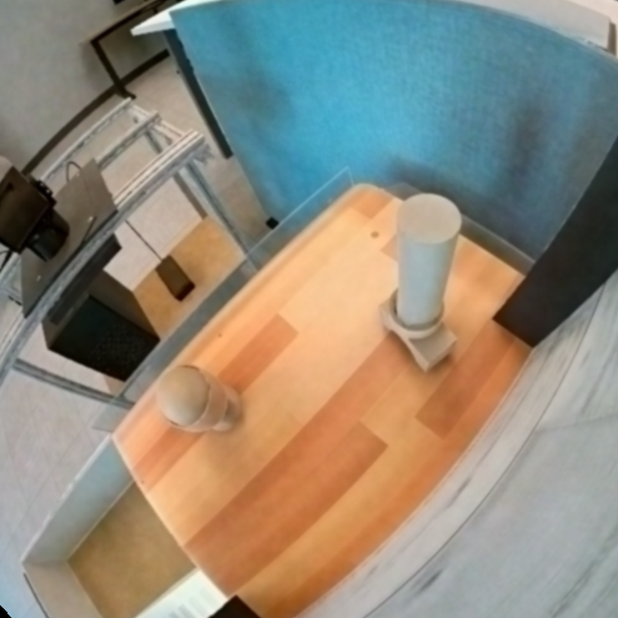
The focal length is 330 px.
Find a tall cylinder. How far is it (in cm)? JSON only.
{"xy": [438, 237], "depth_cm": 13.2}
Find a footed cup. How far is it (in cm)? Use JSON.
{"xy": [230, 411], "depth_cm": 24.4}
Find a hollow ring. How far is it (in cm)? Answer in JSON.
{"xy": [431, 328], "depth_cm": 22.3}
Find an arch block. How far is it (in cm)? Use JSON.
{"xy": [426, 351], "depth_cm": 22.9}
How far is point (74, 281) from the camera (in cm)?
30.2
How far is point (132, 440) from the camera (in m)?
0.25
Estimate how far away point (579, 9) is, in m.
0.23
